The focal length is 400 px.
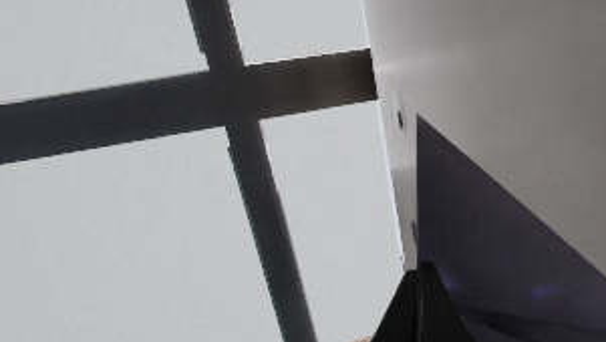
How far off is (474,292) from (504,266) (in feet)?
0.06

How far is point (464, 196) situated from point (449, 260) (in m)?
0.03

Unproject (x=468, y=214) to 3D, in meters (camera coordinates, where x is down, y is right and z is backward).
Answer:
(0.013, 0.049, -0.112)

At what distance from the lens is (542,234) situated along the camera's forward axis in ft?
0.34

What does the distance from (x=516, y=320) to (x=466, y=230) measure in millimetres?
40

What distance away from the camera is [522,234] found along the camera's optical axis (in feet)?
0.35

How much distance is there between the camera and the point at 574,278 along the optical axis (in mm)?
104

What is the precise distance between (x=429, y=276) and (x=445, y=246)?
0.117ft

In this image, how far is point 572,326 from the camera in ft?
0.37

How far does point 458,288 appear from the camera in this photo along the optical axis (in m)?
0.13

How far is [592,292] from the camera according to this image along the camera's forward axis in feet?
0.34

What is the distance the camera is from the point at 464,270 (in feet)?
0.41

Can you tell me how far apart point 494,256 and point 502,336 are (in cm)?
2.3

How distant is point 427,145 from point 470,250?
0.04 meters

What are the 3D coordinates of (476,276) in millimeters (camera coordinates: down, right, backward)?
(35, 56, -124)

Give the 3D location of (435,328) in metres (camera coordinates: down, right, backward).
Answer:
(0.028, 0.024, -0.071)

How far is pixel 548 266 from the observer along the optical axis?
0.350 ft

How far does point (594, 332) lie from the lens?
11.0cm
